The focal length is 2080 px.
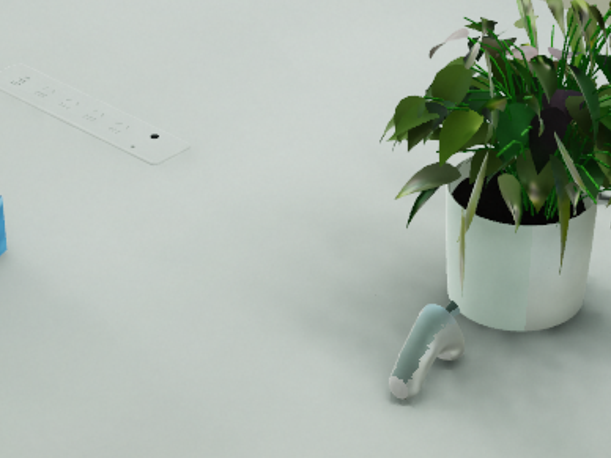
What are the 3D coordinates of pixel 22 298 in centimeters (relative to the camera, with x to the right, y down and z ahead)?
(-28.3, 6.9, 208.8)

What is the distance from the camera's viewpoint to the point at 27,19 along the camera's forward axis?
8.577ft

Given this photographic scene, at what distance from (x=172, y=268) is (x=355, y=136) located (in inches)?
13.17

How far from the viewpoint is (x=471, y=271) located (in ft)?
6.633

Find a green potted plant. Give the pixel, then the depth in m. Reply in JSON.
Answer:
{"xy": [504, 257], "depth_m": 1.991}

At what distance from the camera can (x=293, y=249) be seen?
7.101 feet

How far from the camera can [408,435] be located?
74.80 inches

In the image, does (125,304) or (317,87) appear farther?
(317,87)

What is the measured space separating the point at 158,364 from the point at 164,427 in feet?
0.324

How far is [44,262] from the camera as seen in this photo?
2144mm

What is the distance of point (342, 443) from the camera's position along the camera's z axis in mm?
1890

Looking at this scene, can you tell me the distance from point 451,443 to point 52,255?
502mm

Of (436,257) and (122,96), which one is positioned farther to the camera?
(122,96)

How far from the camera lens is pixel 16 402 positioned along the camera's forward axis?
6.372 ft

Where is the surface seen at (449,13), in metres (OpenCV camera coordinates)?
(0.182, -0.273, 2.631)

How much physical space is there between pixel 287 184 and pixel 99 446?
1.601 ft

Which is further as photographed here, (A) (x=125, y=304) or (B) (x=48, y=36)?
(B) (x=48, y=36)

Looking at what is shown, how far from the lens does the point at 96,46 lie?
2.553 metres
